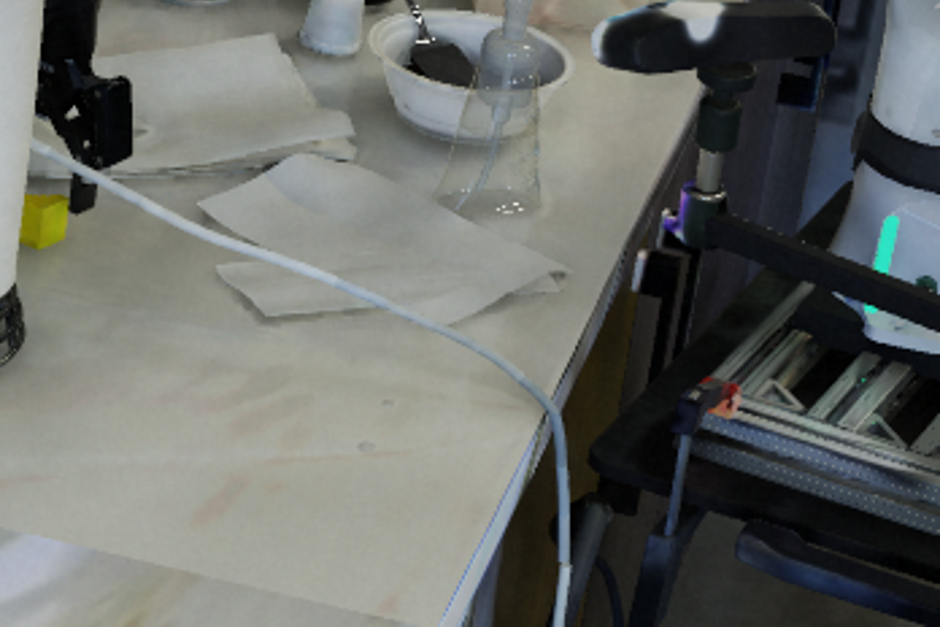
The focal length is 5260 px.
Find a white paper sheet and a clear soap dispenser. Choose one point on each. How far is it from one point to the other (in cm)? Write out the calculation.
White paper sheet: pixel (279, 201), depth ≈ 376.0 cm
Clear soap dispenser: pixel (503, 120), depth ≈ 375.6 cm
Gap in the image plane ≈ 17.0 cm
Depth gap = 376.0 - 375.6 = 0.4 cm
Straight-line distance = √(gap in the image plane² + depth gap²) = √(17.0² + 0.4²) = 17.0 cm
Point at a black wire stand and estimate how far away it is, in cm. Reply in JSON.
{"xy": [14, 309], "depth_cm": 352.6}
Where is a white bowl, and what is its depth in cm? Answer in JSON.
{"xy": [395, 41], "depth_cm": 395.1}
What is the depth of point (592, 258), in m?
3.748
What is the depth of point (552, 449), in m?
3.719
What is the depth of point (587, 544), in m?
3.624
